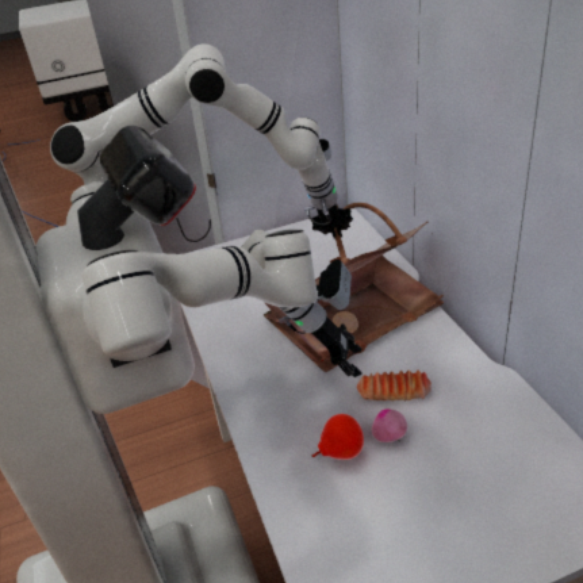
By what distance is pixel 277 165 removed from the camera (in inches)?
71.26

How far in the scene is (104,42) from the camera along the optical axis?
170.9 centimetres

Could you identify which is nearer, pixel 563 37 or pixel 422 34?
pixel 563 37

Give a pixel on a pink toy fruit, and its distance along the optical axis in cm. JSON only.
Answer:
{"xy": [394, 425], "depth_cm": 118.8}

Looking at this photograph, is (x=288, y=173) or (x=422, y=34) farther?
(x=288, y=173)

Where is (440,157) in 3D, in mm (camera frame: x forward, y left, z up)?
(1377, -327, 295)

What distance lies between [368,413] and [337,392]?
86mm

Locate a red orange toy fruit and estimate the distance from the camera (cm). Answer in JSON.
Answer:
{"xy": [337, 444], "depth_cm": 115.1}

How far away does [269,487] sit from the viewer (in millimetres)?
1166

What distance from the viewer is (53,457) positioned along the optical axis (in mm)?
1018

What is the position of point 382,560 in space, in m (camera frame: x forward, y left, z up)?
(1.033, -0.147, -0.436)

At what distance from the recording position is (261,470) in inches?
47.22

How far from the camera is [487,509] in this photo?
1.087 meters

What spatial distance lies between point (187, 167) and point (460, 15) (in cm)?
89.6

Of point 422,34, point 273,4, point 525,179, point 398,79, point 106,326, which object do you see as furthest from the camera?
point 273,4

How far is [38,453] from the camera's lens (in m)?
1.003

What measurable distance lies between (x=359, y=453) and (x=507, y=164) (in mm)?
608

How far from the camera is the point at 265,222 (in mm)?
1900

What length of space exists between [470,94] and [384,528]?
2.661ft
